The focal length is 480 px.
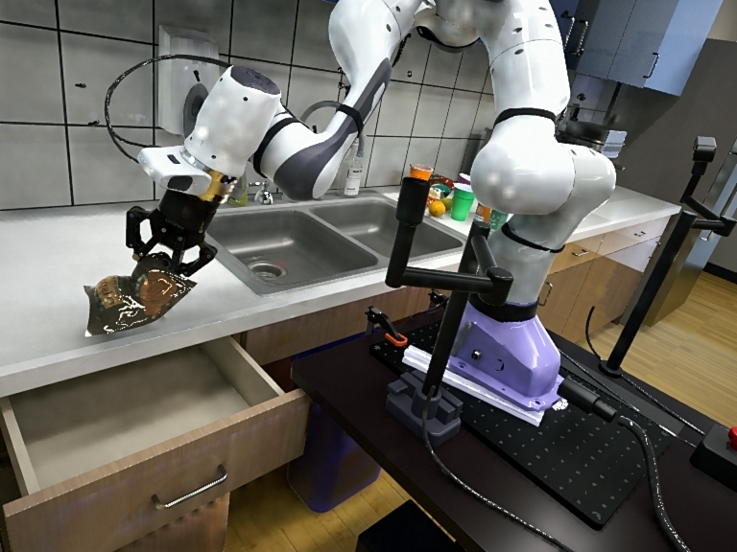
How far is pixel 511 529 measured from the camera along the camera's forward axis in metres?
0.607

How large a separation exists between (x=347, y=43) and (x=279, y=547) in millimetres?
1361

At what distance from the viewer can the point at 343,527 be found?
151.0cm

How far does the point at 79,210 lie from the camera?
1201mm

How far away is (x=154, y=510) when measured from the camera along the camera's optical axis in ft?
2.290

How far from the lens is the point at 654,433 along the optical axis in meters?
0.814

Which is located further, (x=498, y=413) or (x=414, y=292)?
(x=414, y=292)

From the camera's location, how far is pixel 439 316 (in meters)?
1.083

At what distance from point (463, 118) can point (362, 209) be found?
73.4 centimetres

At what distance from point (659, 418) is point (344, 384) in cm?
58.1

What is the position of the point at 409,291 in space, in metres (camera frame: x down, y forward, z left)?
(0.044, 1.328, -0.113)

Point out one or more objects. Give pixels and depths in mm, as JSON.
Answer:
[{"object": "brown snack bag", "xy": [122, 301], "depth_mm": 701}, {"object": "green cup", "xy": [460, 208], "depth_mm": 1703}]

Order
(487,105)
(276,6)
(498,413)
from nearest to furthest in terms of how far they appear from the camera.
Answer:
(498,413) → (276,6) → (487,105)

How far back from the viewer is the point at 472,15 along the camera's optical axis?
74.2 centimetres

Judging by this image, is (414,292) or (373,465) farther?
(373,465)

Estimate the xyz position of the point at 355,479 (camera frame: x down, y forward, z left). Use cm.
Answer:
(66.4, 156.5, 4.2)

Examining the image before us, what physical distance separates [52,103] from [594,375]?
1319 millimetres

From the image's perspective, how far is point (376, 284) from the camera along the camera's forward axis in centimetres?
116.2
